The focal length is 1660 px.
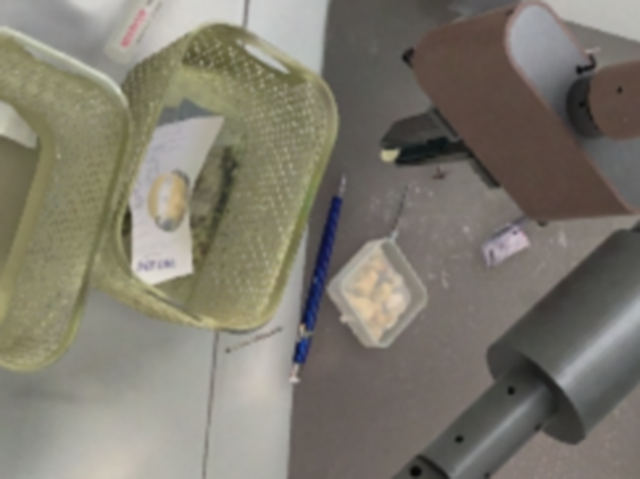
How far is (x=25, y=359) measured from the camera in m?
0.896

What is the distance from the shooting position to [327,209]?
1.107 m

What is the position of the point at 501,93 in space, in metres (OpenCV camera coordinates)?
(0.102, -0.083, 0.941)

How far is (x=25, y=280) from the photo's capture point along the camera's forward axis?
956 mm

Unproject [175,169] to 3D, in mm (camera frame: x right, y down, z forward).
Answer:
(-90, -43, 1029)

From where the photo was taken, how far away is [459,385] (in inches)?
45.82

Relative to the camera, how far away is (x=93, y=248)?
2.992 ft

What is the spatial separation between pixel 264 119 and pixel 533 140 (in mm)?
184

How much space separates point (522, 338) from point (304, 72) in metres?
0.293

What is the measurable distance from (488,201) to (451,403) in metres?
0.148

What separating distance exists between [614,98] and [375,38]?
274mm

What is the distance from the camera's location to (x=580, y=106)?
92.9 centimetres

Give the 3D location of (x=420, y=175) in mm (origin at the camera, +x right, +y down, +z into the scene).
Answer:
(69, -45, 1157)

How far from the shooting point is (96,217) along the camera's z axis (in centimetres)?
92.7

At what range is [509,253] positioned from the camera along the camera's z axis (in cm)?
118.6

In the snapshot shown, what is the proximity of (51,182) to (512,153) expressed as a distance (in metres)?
0.273

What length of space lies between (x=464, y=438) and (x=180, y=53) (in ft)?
1.018

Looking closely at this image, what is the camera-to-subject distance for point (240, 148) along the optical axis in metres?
1.066
